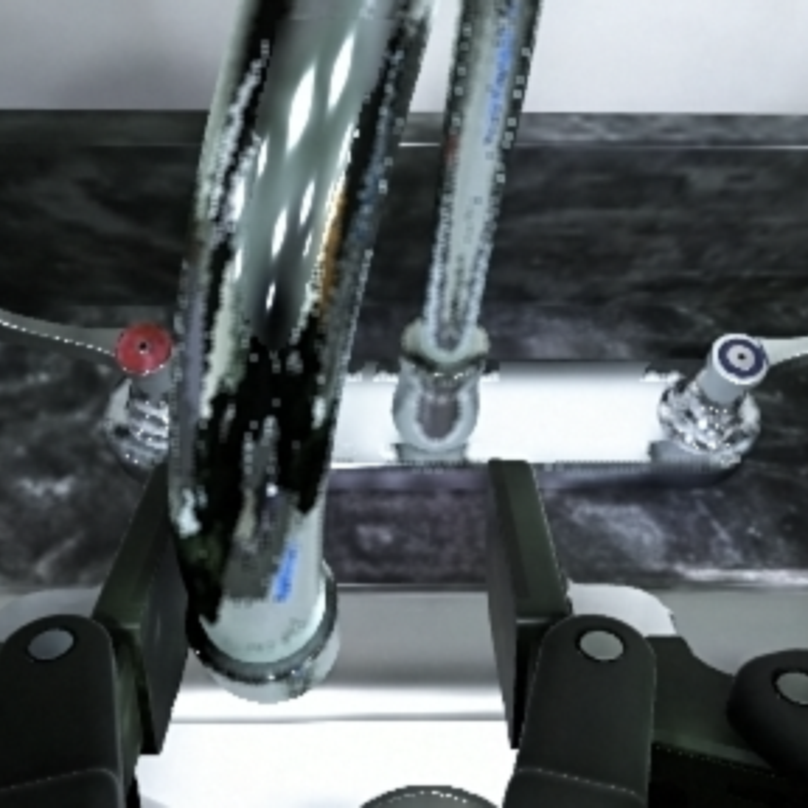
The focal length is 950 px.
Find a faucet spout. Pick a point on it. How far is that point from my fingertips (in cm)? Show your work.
Where the fingertips would meet: pixel (346, 508), depth ≈ 14.8 cm
Faucet spout: pixel (273, 245), depth ≈ 8.3 cm
Ahead = object depth - fingertip depth = 8.3 - 14.8 = -6.5 cm
Right of the fingertips ≈ -0.3 cm
Down from the fingertips ≈ -3.0 cm
Total distance = √(ahead² + right² + down²) = √((-6.5)² + (-0.3)² + (-3.0)²) = 7.2 cm
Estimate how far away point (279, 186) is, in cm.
8.2
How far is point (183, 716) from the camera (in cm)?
46.8
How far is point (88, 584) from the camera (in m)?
0.353
